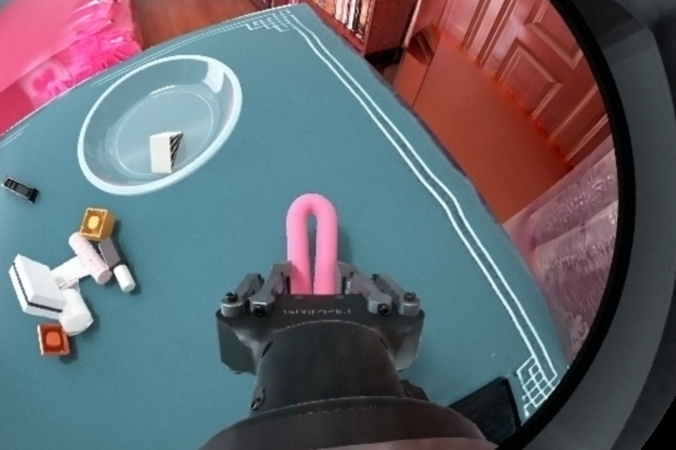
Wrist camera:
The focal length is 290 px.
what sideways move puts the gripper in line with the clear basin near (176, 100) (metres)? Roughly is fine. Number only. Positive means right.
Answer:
-0.19
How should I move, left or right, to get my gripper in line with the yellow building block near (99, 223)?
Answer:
left
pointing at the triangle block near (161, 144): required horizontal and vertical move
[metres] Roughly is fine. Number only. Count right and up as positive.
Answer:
(-0.17, +0.11)
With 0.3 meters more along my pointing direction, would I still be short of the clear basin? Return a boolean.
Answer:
False
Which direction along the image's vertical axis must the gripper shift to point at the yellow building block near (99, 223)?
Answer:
up
